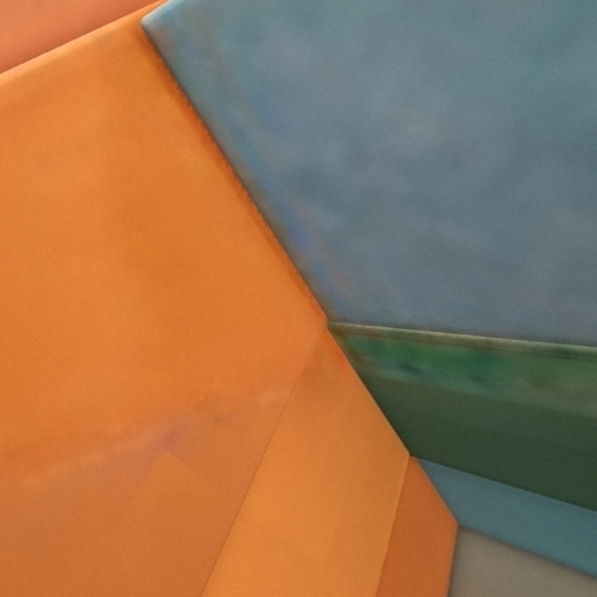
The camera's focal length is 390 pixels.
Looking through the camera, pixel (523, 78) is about 7.6 cm away.
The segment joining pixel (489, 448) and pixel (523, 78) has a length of 20.7 cm.
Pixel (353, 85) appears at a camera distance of 9.4 cm.
